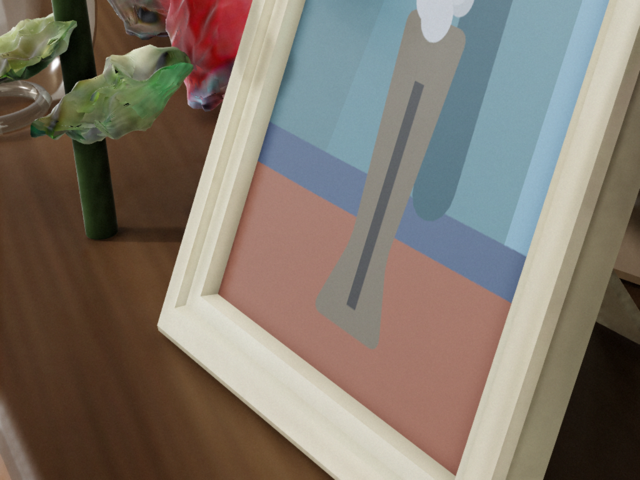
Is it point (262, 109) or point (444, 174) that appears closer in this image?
point (444, 174)

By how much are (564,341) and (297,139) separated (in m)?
0.12

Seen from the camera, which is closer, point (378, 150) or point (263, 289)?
point (378, 150)

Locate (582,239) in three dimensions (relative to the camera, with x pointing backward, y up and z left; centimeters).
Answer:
(-43.6, 0.0, -5.4)

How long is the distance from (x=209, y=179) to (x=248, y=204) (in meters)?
0.01

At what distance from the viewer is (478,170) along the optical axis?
47.5cm

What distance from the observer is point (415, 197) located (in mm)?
493

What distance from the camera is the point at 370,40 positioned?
20.38 inches

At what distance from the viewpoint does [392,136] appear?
19.85 inches

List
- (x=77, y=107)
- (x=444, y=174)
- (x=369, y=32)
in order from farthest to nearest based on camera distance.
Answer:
(x=77, y=107)
(x=369, y=32)
(x=444, y=174)

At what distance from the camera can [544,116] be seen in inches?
18.04

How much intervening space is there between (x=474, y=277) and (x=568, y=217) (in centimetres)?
4.0

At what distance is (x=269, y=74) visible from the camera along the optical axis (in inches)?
21.59

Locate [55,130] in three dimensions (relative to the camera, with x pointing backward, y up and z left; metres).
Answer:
(-0.588, 0.030, 0.073)

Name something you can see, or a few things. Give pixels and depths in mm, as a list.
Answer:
- artificial flower (107, 113): 589 mm

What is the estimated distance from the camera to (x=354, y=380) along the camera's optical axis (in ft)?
1.65

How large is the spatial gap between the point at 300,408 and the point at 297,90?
0.09 m

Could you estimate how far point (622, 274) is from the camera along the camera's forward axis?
0.58m
